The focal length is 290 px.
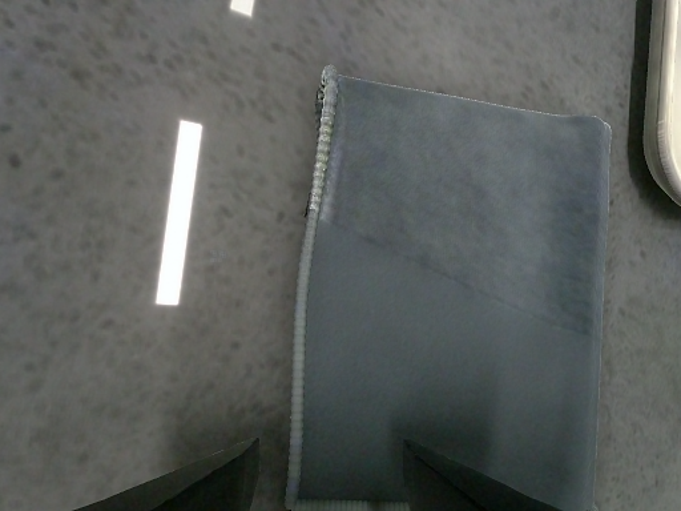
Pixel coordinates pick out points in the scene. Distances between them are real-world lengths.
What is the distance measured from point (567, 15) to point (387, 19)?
0.092 meters

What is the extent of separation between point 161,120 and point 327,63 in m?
0.061

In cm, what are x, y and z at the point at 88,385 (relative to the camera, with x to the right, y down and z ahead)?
(-7.8, 4.0, 8.9)

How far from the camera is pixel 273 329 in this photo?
0.103 meters

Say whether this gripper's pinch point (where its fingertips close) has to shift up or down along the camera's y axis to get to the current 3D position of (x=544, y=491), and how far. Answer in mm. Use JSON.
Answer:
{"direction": "down", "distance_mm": 45}

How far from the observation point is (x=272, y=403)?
0.103 metres

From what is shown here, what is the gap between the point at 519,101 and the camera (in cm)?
12.8

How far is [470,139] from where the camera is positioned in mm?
104

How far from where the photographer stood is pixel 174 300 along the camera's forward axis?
9.5 centimetres

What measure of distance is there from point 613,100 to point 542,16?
55 mm

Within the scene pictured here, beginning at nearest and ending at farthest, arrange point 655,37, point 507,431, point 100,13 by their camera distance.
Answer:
point 100,13 → point 507,431 → point 655,37

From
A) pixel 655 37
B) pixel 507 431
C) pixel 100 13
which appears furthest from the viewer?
pixel 655 37

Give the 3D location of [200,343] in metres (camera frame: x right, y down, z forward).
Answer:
(-0.047, 0.030, 0.097)

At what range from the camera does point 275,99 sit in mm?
103

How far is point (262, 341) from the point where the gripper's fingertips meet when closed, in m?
0.040

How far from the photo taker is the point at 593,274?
0.391 ft

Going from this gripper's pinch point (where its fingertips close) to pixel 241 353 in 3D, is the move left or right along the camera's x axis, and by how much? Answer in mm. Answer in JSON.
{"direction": "left", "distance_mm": 32}

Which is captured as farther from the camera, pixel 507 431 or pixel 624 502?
pixel 624 502

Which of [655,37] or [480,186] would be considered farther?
[655,37]

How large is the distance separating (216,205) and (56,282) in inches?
2.02

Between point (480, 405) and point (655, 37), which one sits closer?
point (480, 405)

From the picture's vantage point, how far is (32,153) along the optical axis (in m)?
0.086

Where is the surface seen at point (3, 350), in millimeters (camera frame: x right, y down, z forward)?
(-98, 28, 84)

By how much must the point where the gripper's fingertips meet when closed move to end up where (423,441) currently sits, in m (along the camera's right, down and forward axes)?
(0.033, 0.016, 0.028)

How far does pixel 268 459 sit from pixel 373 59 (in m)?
0.153

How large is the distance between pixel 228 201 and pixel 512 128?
0.351 feet

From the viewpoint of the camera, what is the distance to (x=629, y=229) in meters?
0.145
